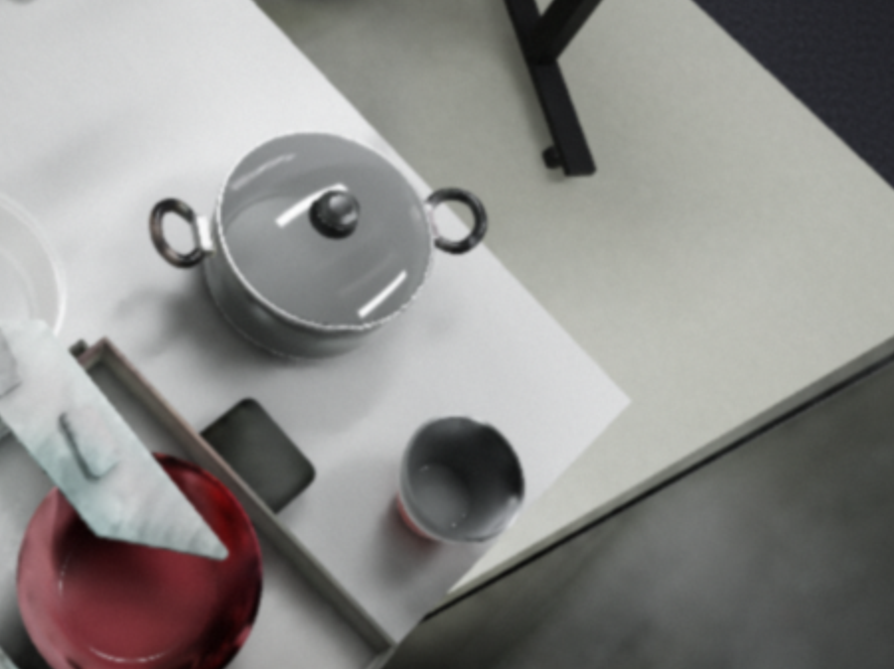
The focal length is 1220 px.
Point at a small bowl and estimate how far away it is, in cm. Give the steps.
Position in the image: (446, 493)
Edge pixels: (460, 413), (460, 543)
Size in the image = 543 - 413 = 130 px
Actual size ≈ 13.2 cm
Distance = focal length × actual size / size in the image = 1220 × 13.2 / 130 = 123.9 cm
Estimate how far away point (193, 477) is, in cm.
113.2
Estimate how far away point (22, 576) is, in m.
1.043
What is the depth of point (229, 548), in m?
1.123
